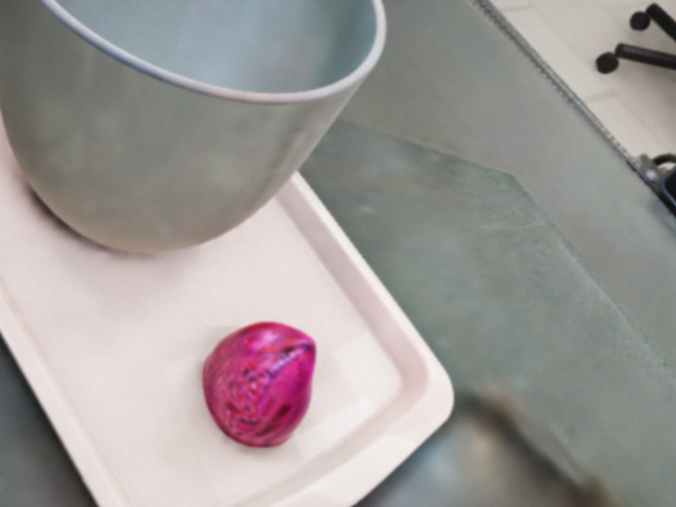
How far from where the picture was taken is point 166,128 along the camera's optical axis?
0.219 meters

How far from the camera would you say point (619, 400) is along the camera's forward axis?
0.376 metres

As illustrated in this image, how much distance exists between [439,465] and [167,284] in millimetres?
126

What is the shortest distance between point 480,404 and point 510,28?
302 millimetres

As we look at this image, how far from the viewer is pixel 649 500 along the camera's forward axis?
1.142ft

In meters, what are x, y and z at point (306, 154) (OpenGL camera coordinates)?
(-0.011, 0.033, -0.265)

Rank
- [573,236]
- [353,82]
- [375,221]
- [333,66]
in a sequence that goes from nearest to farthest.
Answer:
[353,82], [333,66], [375,221], [573,236]

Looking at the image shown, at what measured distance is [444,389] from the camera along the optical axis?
31.9cm

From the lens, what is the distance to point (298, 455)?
284mm

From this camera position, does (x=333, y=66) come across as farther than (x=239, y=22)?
No

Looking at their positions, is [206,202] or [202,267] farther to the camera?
[202,267]

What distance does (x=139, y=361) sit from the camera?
0.278m

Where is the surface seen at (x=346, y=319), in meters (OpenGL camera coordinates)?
(0.003, -0.027, -0.331)

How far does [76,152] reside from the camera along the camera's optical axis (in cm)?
23.4

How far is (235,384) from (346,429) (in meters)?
0.056

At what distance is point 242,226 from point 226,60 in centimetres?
7.0

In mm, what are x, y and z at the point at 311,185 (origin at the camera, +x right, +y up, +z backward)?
(-12, 32, -371)

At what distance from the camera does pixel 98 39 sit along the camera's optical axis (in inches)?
7.91

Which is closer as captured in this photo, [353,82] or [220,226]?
[353,82]

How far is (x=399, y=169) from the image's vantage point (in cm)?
40.6

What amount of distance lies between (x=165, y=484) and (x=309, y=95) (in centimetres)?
13.3

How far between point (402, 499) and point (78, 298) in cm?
13.9

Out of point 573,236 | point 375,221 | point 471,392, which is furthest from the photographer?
point 573,236
